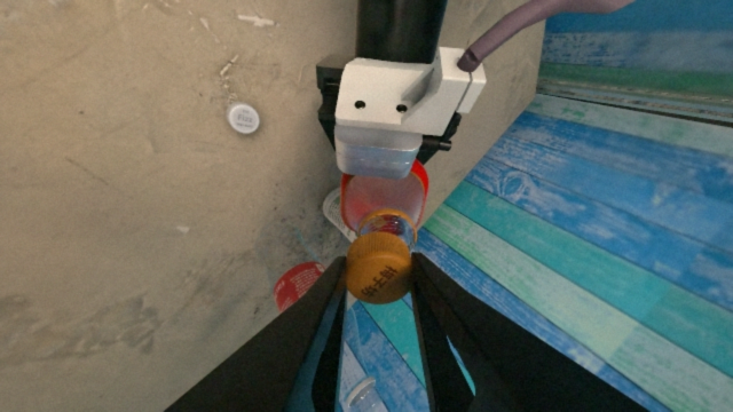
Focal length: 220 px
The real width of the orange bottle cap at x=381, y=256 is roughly 0.03 m.
